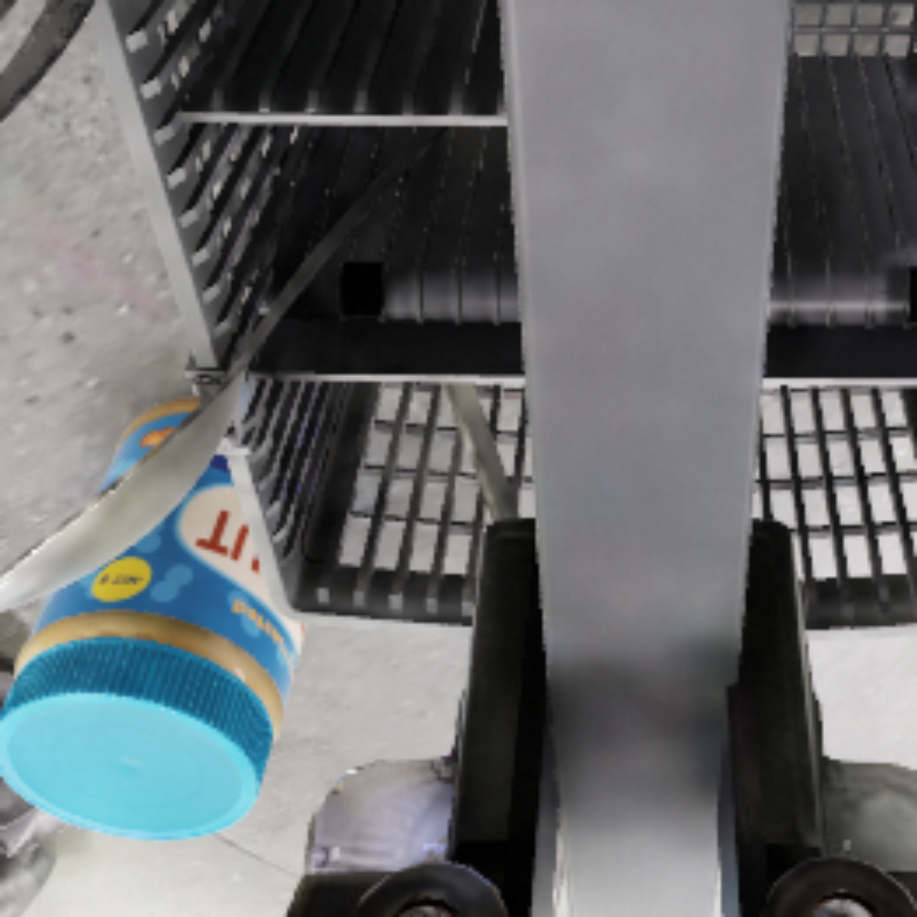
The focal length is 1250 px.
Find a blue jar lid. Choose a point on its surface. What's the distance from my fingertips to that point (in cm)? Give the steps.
Where the fingertips would meet: at (636, 579), depth: about 13.0 cm
Blue jar lid: at (124, 712), depth: about 32.9 cm
Ahead = object depth - fingertip depth = 32.9 - 13.0 = 19.9 cm
Right of the fingertips: about -13.5 cm
Down from the fingertips: about 4.9 cm
Total distance = sqrt(ahead^2 + right^2 + down^2) = sqrt(19.9^2 + (-13.5)^2 + 4.9^2) = 24.5 cm
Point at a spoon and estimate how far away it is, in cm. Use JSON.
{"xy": [47, 568], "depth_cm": 17.2}
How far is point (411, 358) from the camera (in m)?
0.225
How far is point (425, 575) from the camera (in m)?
0.265
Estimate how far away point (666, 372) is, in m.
0.085
